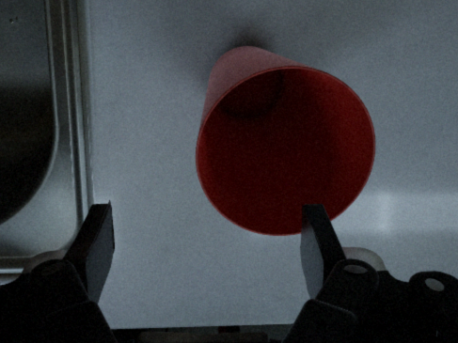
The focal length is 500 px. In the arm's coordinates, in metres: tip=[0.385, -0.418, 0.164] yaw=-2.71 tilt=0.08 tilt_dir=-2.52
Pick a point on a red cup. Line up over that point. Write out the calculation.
Red cup: at (260, 159)
Going straight down, the gripper lands at: (200, 147)
Offset right in the picture ≈ 0.042 m
Offset up in the picture ≈ -0.033 m
Picture right, in the arm's axes = (cos(yaw), sin(yaw)) = (cos(-2.71), sin(-2.71)) = (-0.908, -0.418)
Picture up, in the arm's axes = (-sin(yaw), cos(yaw)) = (0.418, -0.908)
Move = offset right × picture right + offset up × picture up = 0.042 × (-0.908, -0.418) + (-0.033) × (0.418, -0.908) = (-0.052, 0.012) m
New position = tip + move = (0.385, -0.418) + (-0.052, 0.012) = (0.333, -0.406) m
Distance to move = √((-0.052)² + 0.012²) = 0.053 m
Lined up before moving (within 0.02 m)? 0.053 ≥ 0.02, so no
